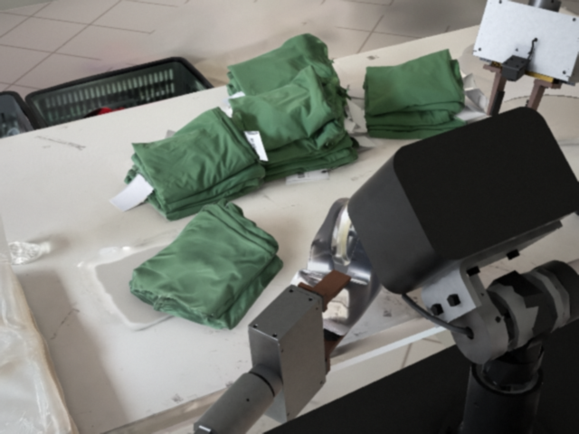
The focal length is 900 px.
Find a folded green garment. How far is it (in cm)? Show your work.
Pixel: (204, 161)
Opposite edges: (146, 177), (252, 131)
Size in pixels = √((252 − 146)² + (177 − 131)²) = 116 px
True size ≈ 19.2 cm
Depth = focal length × true size ÷ size in pixels = 900 × 19.2 ÷ 116 = 149.0 cm
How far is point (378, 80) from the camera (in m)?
1.718
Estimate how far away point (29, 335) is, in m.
1.174
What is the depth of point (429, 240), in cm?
47.4
